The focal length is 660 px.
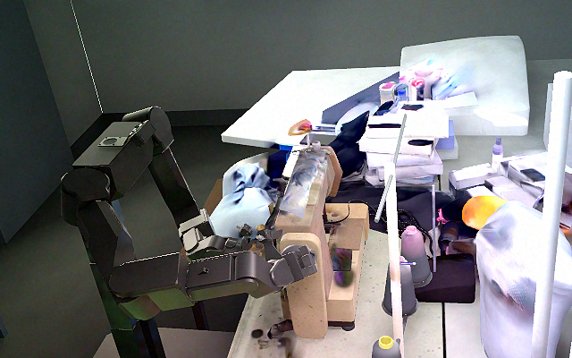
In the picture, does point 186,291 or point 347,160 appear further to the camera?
point 347,160

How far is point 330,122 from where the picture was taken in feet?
9.58

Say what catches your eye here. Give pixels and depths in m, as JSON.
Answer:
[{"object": "white box", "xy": [428, 123], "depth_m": 2.326}]

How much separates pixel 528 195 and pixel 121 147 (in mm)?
1286

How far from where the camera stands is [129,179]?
1821 millimetres

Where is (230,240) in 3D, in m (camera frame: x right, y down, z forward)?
(-0.161, 0.177, 1.895)

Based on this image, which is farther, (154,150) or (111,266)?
(154,150)

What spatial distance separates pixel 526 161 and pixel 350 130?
0.69 m

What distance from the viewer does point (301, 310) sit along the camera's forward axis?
5.689ft

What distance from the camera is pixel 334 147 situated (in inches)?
100.43

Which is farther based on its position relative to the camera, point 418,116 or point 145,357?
point 418,116

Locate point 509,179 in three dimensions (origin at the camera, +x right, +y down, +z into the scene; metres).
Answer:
(0.769, 0.002, 2.254)

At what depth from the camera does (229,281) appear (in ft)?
4.51

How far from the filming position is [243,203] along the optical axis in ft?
8.79

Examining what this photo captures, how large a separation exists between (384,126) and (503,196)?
478 millimetres

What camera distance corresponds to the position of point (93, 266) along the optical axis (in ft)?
6.58

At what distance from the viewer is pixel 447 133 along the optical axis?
7.516 ft

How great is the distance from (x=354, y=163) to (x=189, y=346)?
0.94 meters
